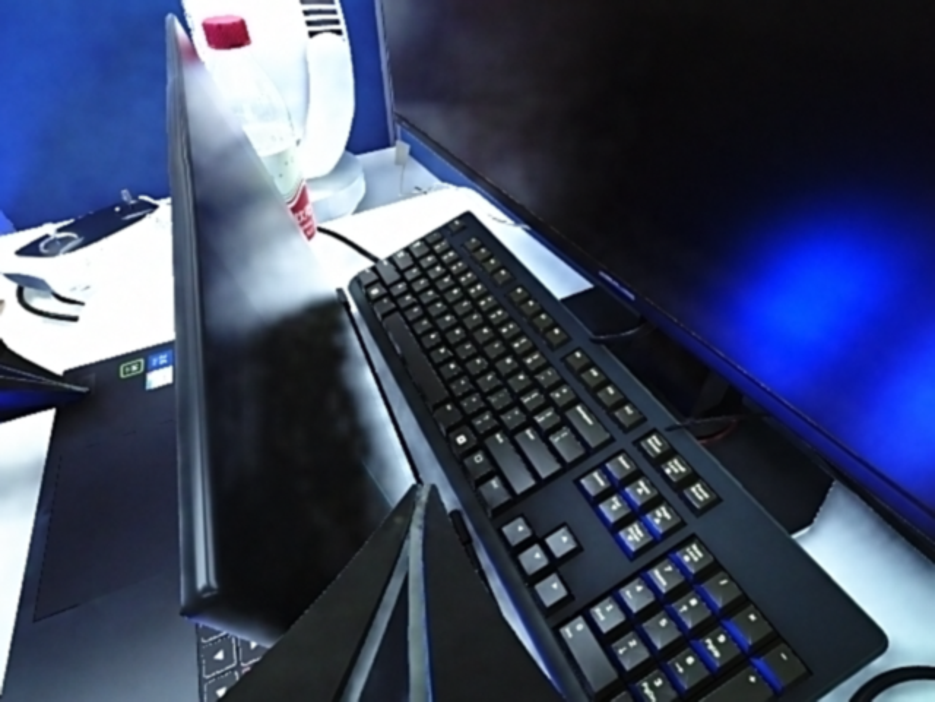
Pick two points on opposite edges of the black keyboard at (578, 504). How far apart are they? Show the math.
Actual size ≈ 15.1 cm
Endpoints: (499, 582), (670, 414)
Apparent size = √((670 − 499)² + (582 − 414)²) = 240 px
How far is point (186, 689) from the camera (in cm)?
25.3
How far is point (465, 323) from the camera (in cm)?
42.0
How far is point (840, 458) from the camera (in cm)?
20.6
